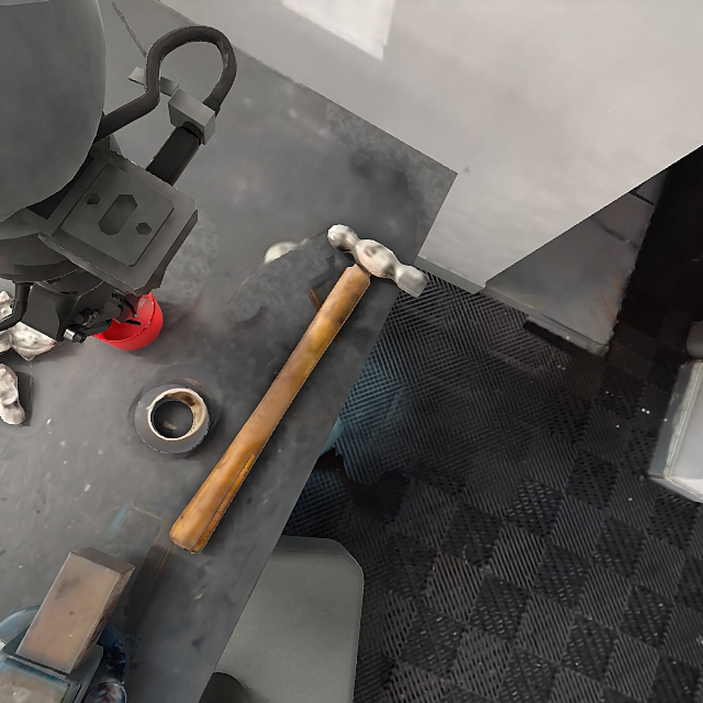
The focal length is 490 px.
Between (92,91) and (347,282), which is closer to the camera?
(92,91)

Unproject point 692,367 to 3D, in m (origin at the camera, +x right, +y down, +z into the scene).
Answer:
(1.085, 0.051, 1.550)

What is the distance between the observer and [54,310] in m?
0.272

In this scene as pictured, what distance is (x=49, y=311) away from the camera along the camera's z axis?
273 mm

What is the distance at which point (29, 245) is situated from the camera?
0.575 feet

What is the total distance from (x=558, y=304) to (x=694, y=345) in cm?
49.6

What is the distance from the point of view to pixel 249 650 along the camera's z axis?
0.989 m

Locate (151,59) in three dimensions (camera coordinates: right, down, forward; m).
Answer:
(-0.076, -0.110, 0.184)

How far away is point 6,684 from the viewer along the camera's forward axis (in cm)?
31.5

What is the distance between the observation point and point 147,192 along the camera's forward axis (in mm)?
179

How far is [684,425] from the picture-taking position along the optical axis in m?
1.486

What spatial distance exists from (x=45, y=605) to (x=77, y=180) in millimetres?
306

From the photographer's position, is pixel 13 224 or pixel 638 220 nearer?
pixel 13 224

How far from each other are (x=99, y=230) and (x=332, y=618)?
1053mm

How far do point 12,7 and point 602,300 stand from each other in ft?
5.447

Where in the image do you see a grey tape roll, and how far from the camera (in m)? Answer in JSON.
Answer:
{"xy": [200, 411], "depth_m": 0.416}

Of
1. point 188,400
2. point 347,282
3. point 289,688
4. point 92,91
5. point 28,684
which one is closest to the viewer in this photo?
point 92,91

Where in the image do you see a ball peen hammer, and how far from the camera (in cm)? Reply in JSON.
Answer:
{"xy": [230, 473], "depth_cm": 40.9}

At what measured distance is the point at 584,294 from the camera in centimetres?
151.3
